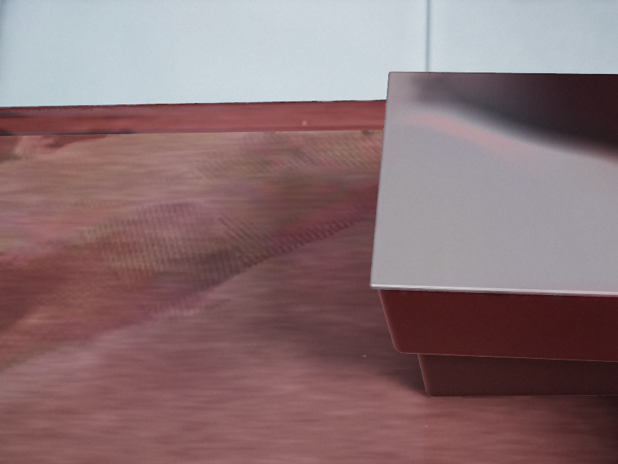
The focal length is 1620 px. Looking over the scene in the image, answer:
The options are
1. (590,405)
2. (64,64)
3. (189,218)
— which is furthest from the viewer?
(64,64)

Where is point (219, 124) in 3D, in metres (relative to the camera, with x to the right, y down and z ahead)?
(-0.040, -0.048, 0.718)

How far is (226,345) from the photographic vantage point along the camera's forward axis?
0.677 meters

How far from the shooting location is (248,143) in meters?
0.711

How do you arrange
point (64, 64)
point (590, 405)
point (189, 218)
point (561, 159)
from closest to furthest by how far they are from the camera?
point (561, 159) < point (590, 405) < point (189, 218) < point (64, 64)

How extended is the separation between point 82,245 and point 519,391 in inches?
7.85

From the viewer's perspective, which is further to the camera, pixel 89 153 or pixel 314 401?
pixel 89 153

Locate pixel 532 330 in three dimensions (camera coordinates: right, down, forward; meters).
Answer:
(0.076, 0.033, 0.548)

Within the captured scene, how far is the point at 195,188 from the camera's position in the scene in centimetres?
70.6

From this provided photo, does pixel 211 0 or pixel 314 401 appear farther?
pixel 211 0

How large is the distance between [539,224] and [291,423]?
182 mm

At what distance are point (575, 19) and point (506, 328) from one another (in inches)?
42.51

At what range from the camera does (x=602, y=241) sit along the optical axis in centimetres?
51.3

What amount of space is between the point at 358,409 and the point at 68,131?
7.31 inches

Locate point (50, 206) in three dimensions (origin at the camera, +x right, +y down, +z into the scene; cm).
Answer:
(-11.3, -1.1, 71.3)

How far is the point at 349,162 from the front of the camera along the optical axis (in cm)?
70.1

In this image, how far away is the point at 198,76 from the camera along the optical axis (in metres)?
1.614

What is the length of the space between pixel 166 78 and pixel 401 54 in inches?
9.24

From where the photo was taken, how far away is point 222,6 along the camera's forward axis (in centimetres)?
164.1

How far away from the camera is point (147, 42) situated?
163.7 centimetres

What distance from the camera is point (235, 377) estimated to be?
0.671m

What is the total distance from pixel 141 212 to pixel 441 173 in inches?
8.30

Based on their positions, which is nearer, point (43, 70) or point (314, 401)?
point (314, 401)
